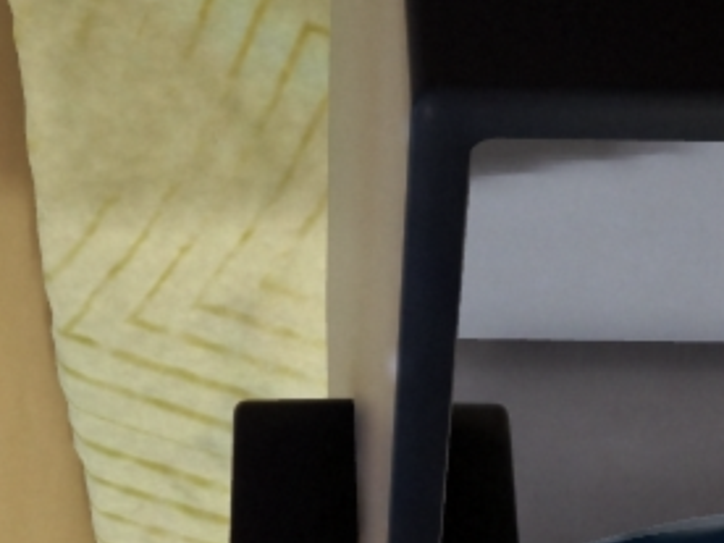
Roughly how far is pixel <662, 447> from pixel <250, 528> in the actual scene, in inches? approximately 4.1 inches
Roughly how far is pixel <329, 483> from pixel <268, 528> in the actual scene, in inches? approximately 0.2 inches
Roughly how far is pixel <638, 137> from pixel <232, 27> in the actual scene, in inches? approximately 7.1 inches
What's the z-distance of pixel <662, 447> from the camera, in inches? approximately 8.7 inches
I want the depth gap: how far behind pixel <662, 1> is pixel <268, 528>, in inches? approximately 1.8 inches
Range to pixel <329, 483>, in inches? approximately 4.9 inches
